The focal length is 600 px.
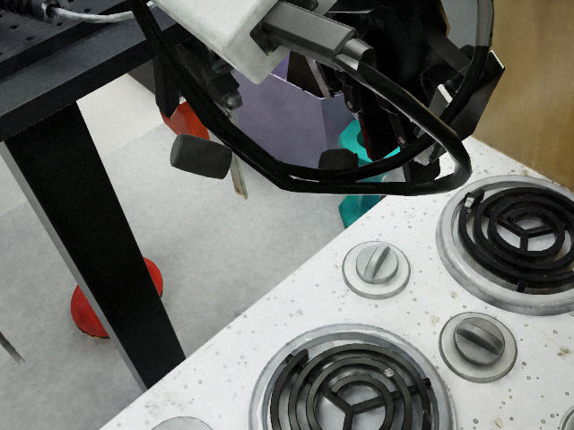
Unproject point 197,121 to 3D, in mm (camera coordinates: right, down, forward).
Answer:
(-92, -96, 614)

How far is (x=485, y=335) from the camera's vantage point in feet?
1.326

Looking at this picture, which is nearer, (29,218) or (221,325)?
(221,325)

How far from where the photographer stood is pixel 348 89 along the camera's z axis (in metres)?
0.331

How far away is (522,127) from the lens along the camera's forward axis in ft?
1.680

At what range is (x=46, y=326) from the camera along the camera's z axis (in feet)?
3.718

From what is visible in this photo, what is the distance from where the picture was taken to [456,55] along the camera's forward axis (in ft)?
0.833

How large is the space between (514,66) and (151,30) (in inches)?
13.47

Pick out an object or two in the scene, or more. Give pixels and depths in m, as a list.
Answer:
- hob knob [385, 266]: 0.460 m
- grey cable [91, 18]: 0.424 m

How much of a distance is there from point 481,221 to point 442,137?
1.143 feet

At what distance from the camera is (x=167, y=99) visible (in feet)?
2.035

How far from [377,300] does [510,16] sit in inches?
9.55

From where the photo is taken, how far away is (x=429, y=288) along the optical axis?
45.7 cm

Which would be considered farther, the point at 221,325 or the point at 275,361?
the point at 221,325

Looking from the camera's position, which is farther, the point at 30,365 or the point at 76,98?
the point at 30,365

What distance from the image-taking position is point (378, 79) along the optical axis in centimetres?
15.5

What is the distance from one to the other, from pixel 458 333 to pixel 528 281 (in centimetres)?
6.8

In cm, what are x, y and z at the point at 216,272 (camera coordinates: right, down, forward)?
(-14.0, 11.5, 118.5)
